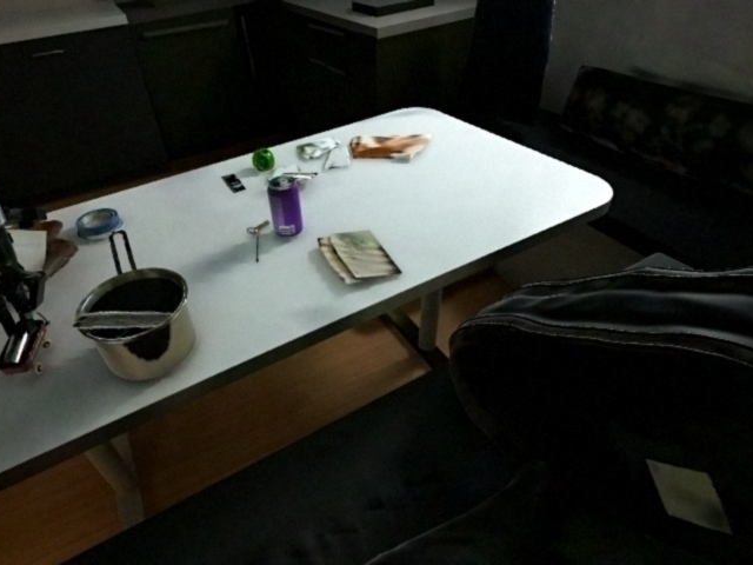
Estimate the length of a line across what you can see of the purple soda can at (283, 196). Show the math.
Actual size: about 13.2 cm
Edge pixels: (280, 175), (289, 237)
Apparent size = sqrt((289 - 280)^2 + (237 - 175)^2) = 63 px
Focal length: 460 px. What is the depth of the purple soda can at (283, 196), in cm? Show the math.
Depth = focal length * actual size / apparent size = 460 * 13.2 / 63 = 96.4 cm
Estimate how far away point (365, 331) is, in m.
1.797
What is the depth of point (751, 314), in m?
0.523
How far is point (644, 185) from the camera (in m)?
1.485
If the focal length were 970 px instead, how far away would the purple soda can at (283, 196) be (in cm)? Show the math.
Depth = focal length * actual size / apparent size = 970 * 13.2 / 63 = 203.2 cm
